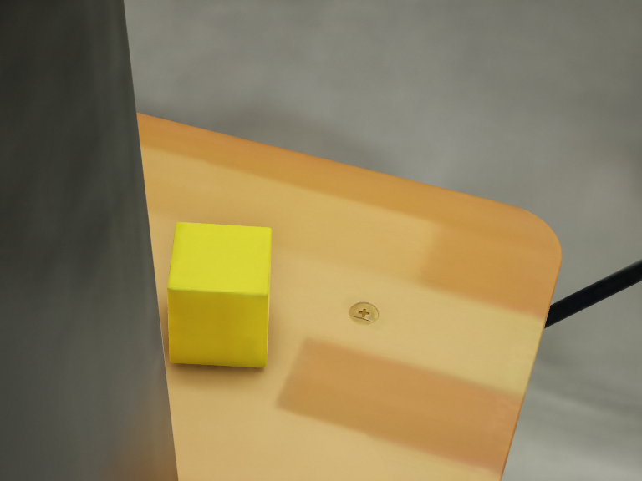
**How far is the point at x=624, y=109 from me, looking through this camera?
A. 22 inches B. 34 inches C. 54 inches D. 86 inches**
C.

**camera distance: the yellow block located at x=217, y=268 less than the point at x=126, y=134?
A. No B. Yes**
A.

**Estimate how far from the lens the point at x=465, y=376 is.
A. 5 inches B. 15 inches C. 9 inches**
B.

**Of the point at x=518, y=388 and the point at x=279, y=12, which lies nearer to the camera?
A. the point at x=279, y=12 B. the point at x=518, y=388**
B.

**What distance is there between the yellow block located at x=217, y=268 and the point at x=325, y=16?
A. 45 inches B. 124 inches C. 75 inches**
A.

